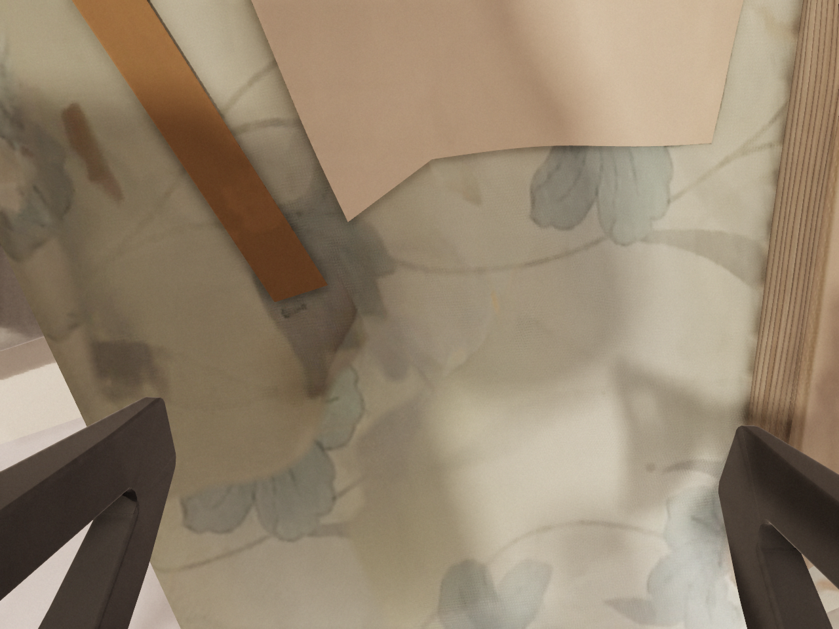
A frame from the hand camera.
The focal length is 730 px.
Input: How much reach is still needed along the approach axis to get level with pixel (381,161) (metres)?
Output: 0.221
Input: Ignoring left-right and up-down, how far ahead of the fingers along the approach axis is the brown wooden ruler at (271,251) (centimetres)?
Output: 19.6
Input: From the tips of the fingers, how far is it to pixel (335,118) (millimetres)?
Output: 228
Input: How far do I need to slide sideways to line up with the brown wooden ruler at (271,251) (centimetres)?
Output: left: 8.0
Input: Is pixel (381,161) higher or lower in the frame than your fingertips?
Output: Higher.
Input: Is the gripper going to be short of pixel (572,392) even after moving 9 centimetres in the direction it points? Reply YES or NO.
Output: YES.
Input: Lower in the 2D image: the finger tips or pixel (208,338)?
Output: The finger tips.
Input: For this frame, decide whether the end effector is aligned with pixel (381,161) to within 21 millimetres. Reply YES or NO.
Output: NO.
